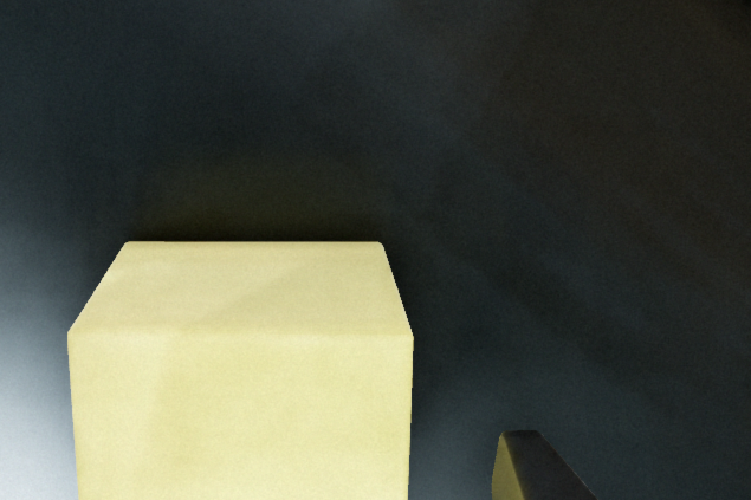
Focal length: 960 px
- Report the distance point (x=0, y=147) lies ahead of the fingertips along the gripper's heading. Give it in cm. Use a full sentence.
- The gripper's remaining advance to be level with point (x=0, y=147) is 3.7cm.
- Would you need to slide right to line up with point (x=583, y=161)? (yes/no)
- Yes
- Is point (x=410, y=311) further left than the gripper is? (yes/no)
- No
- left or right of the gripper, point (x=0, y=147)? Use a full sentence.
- Point (x=0, y=147) lies to the gripper's left.
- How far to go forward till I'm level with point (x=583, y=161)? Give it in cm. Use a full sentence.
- For the fingertips to be even with point (x=583, y=161), the arm must advance 3.6cm.
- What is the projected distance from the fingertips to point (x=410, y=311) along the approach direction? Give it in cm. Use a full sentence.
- The axial distance from the jaws to point (x=410, y=311) is 2.9cm.
